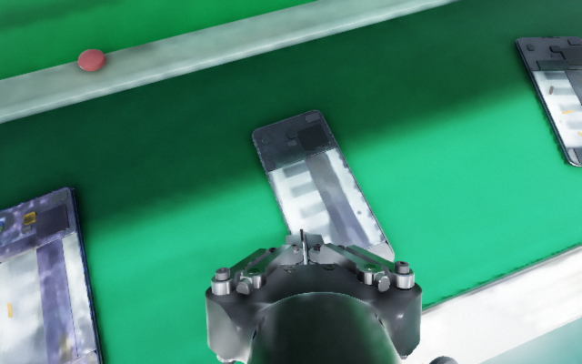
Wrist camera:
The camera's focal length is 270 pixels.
Question: What's the distance to the spot at pixel (5, 204) from the camera position in centimeters? Round it. Say it as you would aloud.
Answer: Twenty-five centimetres.

Question: Which is closer to where the photo was taken from, the spot at pixel (329, 179) or the spot at pixel (410, 96)?
Answer: The spot at pixel (329, 179).

Question: The spot at pixel (116, 73) vs the spot at pixel (541, 348): is the first one farther from the camera? Reply YES or NO.
Answer: YES.

Question: which one is more distant the spot at pixel (162, 343) or the spot at pixel (117, 166)
Answer: The spot at pixel (117, 166).

Question: Give an estimate of the distance between the spot at pixel (117, 166) and the spot at pixel (410, 96). Use centimeters. Round it. Say it as you would aloud.
Answer: Thirty-one centimetres.

